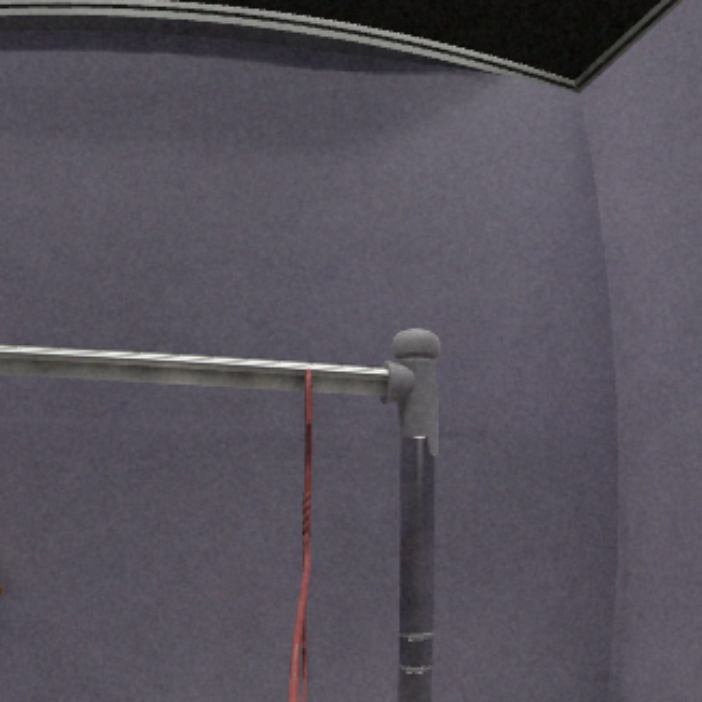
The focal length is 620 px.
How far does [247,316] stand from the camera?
0.614m

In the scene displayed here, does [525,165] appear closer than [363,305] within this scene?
No

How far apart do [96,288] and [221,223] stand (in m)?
0.145

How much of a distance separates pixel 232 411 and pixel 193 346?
7.4 centimetres

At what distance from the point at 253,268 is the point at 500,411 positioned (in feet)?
0.980

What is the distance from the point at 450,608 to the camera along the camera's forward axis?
0.599 meters

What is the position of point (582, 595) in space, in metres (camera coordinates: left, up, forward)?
(-0.263, -0.268, 0.627)

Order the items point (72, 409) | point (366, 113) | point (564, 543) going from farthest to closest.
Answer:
1. point (366, 113)
2. point (564, 543)
3. point (72, 409)

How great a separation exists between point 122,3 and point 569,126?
1.887ft

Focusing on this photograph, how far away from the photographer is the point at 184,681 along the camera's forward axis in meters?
0.519

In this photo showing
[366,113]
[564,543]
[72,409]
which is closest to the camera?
[72,409]

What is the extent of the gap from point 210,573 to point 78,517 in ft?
0.449

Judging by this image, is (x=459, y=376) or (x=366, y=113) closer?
(x=459, y=376)

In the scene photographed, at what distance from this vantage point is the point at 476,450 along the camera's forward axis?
638mm

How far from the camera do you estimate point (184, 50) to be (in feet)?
2.161

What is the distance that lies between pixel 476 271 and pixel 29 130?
518 mm

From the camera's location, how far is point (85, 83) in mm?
616

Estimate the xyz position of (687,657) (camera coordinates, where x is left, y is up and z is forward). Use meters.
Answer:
(-0.347, -0.299, 0.510)

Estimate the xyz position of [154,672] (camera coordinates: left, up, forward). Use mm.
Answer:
(185, -304, 513)

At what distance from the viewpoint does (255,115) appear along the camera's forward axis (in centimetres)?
66.5

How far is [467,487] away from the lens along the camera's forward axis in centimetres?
62.8

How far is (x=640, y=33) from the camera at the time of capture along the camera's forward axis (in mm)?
654

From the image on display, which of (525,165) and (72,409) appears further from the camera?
(525,165)
